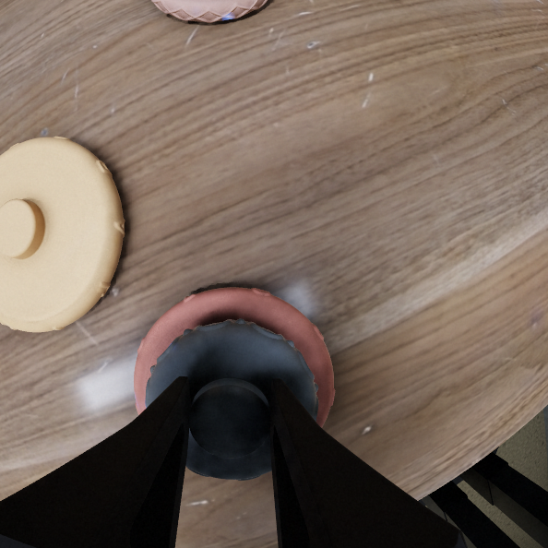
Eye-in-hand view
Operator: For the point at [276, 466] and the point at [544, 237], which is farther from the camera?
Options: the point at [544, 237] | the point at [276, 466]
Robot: the point at [544, 237]
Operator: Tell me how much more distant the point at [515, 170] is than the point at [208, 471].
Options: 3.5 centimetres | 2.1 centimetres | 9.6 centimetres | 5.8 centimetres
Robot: 5.8 centimetres
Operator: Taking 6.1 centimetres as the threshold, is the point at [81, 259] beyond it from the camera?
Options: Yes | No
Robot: Yes
